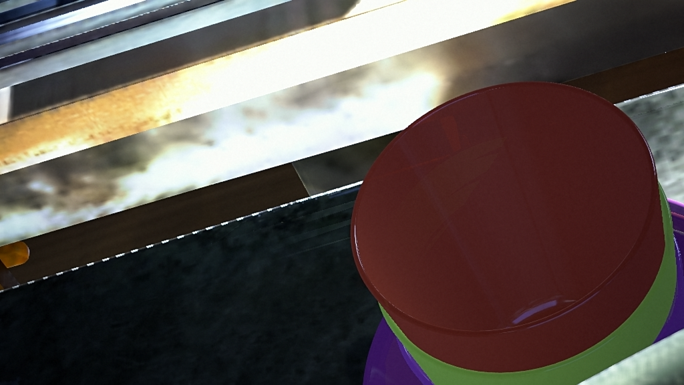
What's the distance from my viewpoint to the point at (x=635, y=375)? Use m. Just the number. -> 0.137
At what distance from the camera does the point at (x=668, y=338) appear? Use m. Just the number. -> 0.143
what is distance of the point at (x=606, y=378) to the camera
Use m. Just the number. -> 0.141
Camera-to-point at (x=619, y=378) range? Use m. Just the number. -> 0.139
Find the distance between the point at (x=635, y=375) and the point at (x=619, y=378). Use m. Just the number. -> 0.002
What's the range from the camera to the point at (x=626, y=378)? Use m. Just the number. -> 0.138
